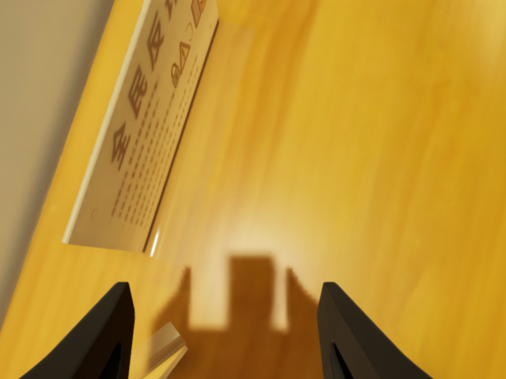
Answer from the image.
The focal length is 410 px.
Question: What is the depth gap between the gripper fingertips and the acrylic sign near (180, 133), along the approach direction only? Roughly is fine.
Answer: about 15 cm

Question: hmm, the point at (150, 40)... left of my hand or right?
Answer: left

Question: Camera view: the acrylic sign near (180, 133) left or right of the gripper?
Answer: left

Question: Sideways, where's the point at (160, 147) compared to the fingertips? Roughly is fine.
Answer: 3 cm to the left

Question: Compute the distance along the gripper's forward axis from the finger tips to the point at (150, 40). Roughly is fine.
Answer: about 10 cm

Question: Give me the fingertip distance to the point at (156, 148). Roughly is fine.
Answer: about 12 cm

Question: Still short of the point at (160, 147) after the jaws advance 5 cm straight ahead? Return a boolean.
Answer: true

